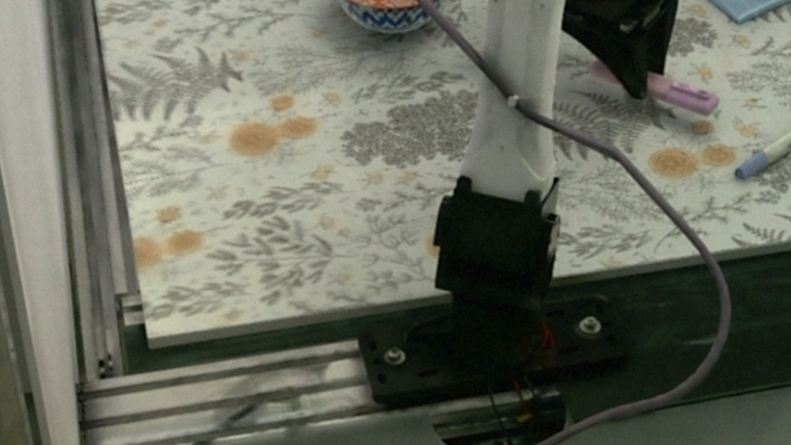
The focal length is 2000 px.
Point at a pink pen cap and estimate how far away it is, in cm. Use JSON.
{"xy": [696, 105], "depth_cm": 172.2}
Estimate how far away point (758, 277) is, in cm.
160.2
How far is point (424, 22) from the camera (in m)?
1.85
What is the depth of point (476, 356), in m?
1.50
